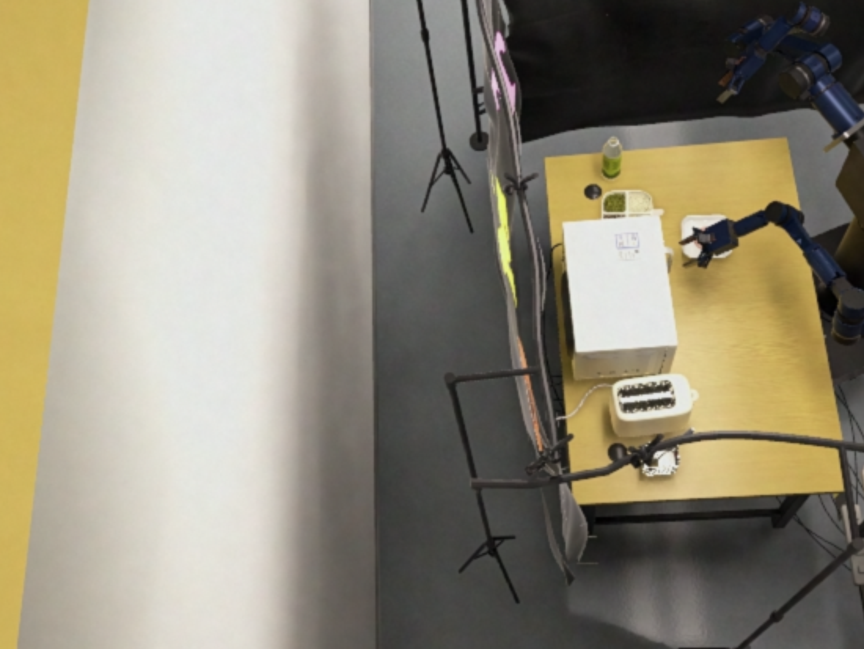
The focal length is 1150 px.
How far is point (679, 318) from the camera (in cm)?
359.2
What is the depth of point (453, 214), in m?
4.64
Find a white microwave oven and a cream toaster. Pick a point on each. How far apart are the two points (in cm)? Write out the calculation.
White microwave oven: pixel (599, 280), depth ~ 340.2 cm
Cream toaster: pixel (648, 415), depth ~ 331.2 cm
Offset in the image plane ~ 40.9 cm
Depth offset = 340.2 - 331.2 = 9.0 cm
Distance = sqrt(offset in the image plane**2 + depth offset**2) = sqrt(40.9**2 + 9.0**2) = 41.9 cm
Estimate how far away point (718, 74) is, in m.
4.38
